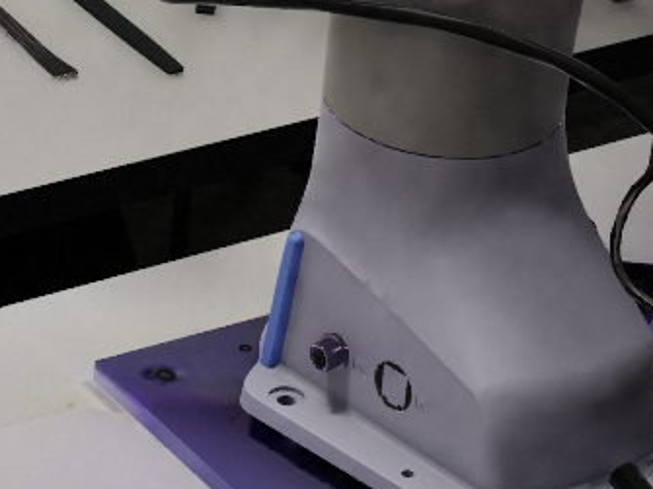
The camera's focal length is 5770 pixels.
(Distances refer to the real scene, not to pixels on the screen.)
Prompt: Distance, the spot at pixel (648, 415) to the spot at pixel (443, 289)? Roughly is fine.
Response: ~0.1 m.

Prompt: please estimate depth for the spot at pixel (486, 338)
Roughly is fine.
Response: ~2.6 m.

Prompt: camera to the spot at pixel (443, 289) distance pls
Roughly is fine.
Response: ~2.6 m.

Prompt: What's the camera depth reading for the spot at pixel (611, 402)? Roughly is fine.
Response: ~2.6 m.

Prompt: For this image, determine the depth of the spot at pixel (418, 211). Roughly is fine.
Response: ~2.6 m.

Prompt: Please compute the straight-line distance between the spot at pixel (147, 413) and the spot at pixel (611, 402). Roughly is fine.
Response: ~0.2 m.

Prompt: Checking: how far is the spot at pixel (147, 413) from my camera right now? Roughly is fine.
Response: ~2.6 m.

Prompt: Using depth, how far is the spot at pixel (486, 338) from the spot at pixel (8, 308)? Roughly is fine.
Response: ~0.3 m.

